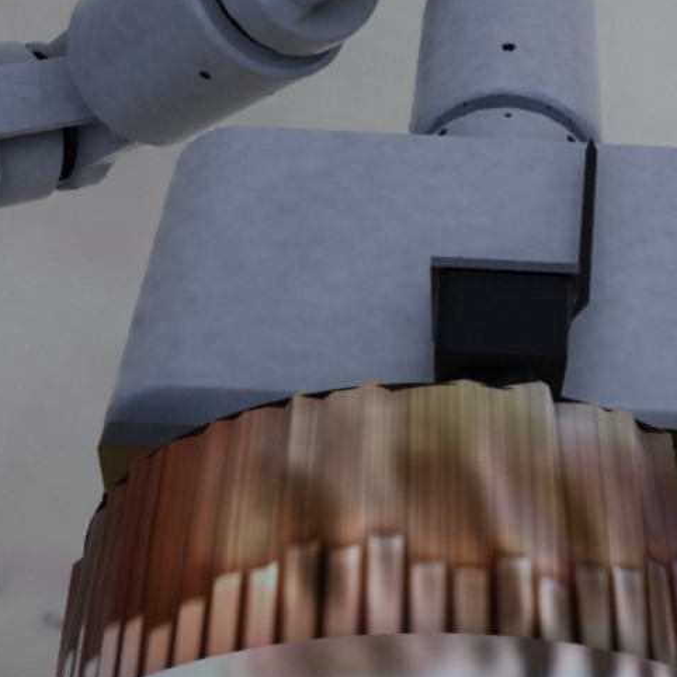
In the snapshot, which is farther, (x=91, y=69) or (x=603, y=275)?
(x=91, y=69)

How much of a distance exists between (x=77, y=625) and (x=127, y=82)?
409 millimetres

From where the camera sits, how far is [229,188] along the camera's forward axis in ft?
1.16

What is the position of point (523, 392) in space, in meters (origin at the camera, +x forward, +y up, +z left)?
(0.172, -0.006, -0.021)

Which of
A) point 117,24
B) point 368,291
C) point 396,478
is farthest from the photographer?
point 117,24

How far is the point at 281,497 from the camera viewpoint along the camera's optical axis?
167mm

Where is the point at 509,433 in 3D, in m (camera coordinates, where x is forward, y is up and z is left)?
(0.169, -0.010, -0.019)

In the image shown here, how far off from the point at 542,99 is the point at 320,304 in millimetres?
95

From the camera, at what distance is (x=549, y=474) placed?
16.5cm

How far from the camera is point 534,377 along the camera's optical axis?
0.914 feet

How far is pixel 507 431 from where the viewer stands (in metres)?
0.17

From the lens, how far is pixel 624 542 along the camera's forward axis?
0.539 feet

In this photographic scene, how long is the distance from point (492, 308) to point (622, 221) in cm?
7.7

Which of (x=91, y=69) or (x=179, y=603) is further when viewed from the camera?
(x=91, y=69)

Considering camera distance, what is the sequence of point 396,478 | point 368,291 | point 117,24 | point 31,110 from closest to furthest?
1. point 396,478
2. point 368,291
3. point 117,24
4. point 31,110

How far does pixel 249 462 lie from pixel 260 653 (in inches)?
1.02

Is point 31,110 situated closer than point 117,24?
No

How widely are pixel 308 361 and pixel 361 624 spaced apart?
0.514 feet

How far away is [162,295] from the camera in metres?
0.33

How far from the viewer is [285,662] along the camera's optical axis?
15.2cm

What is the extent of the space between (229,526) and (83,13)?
0.45 metres

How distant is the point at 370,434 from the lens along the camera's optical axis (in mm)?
168

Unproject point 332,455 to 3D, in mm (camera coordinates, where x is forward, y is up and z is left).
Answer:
(169, -13, 1)
